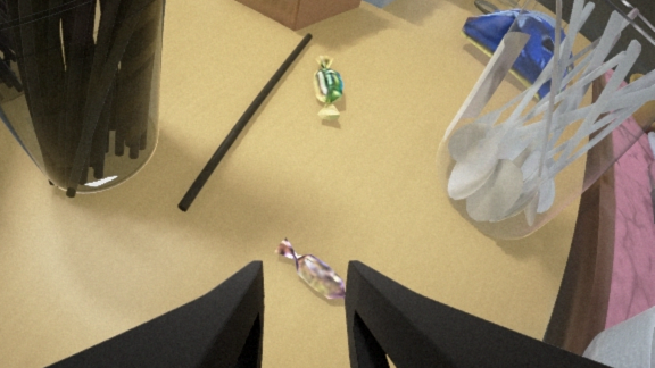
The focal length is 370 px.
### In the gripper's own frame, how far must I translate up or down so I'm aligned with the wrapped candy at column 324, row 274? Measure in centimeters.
Move the gripper 4.2 centimeters down.

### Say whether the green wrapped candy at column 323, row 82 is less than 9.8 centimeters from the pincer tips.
no

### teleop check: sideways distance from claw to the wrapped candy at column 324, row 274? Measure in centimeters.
I'd say 1.2 centimeters to the right.

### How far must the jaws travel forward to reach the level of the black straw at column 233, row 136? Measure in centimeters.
13.4 centimeters forward.

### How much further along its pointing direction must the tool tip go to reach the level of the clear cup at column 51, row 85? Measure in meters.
0.039 meters ahead.

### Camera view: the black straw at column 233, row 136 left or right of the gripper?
Looks like left.

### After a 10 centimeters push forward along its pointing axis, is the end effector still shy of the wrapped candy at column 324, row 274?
no

